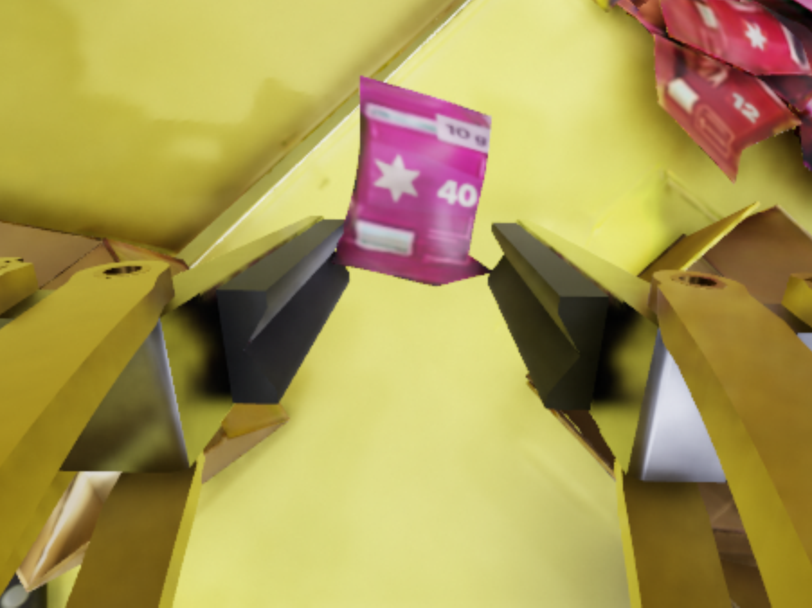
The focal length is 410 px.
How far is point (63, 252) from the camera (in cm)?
16.8
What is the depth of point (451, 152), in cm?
12.2
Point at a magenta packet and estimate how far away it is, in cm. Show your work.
Pixel: (418, 164)
Opposite edges: (409, 280), (437, 97)
Span in pixels = √((437 − 409)² + (280 − 97)²) = 185 px
Actual span ≈ 5.7 cm
Depth = focal length × actual span / span in pixels = 410 × 5.7 / 185 = 12.6 cm
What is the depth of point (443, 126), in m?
0.123
